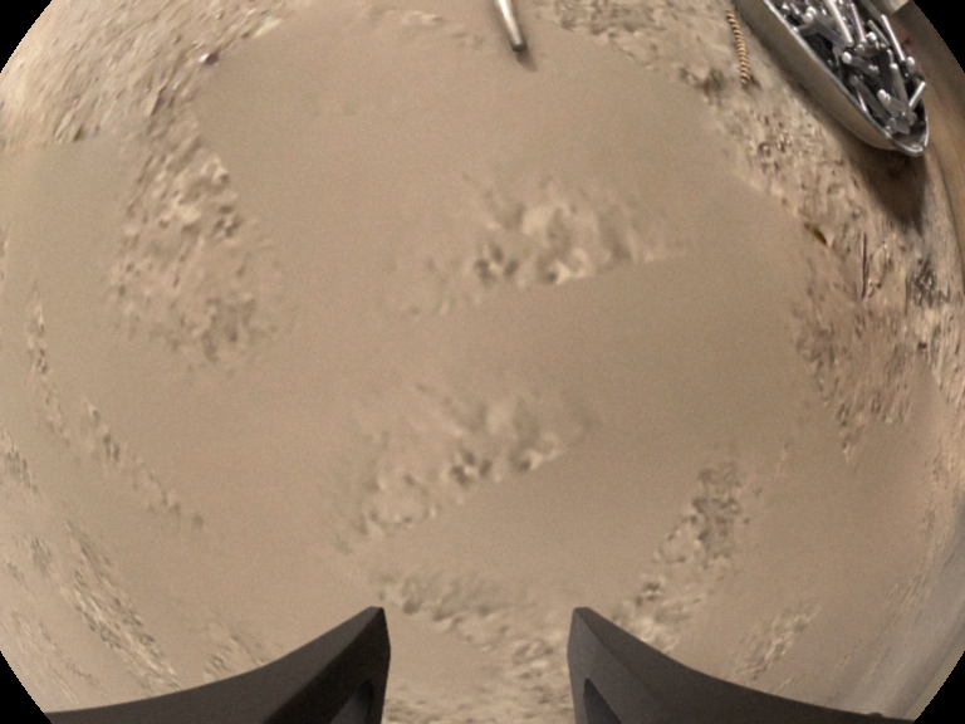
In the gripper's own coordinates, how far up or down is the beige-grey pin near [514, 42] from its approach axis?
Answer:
Up by 18.5 cm.
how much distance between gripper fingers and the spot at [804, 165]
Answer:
~25.7 cm.
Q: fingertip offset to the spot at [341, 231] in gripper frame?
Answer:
Left by 5.3 cm; up by 9.8 cm; forward by 7.7 cm.
